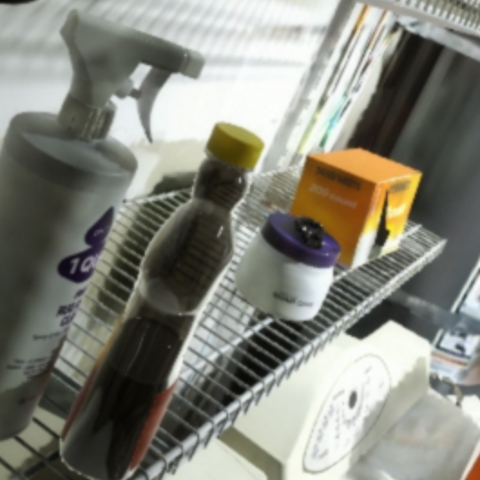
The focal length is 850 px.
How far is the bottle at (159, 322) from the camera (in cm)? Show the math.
Actual size ≈ 22.2 cm
Endpoints: (87, 476), (235, 164)
Apparent size = sqrt((235 - 87)^2 + (476 - 164)^2) = 345 px
Distance = focal length * actual size / apparent size = 850 * 22.2 / 345 = 54.7 cm
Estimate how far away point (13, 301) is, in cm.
50.9
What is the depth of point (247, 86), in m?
1.285
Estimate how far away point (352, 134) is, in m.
1.986
